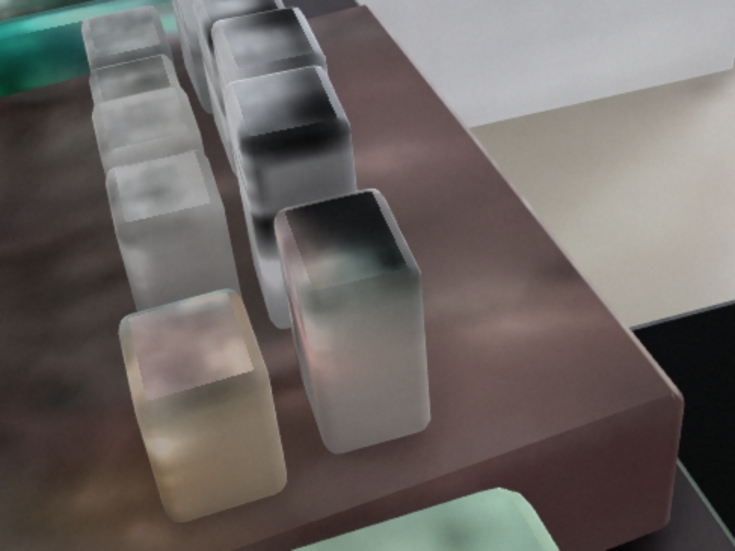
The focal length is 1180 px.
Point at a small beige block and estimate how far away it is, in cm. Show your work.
Pixel: (224, 438)
Edges: (176, 302), (232, 507)
Apparent span = √((232 − 176)² + (507 − 302)²) = 213 px
Real span ≈ 3.4 cm
Depth = focal length × real span ÷ apparent span = 1180 × 3.4 ÷ 213 = 18.8 cm
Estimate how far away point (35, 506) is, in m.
0.20
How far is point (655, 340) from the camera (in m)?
0.60
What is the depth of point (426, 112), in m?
0.28
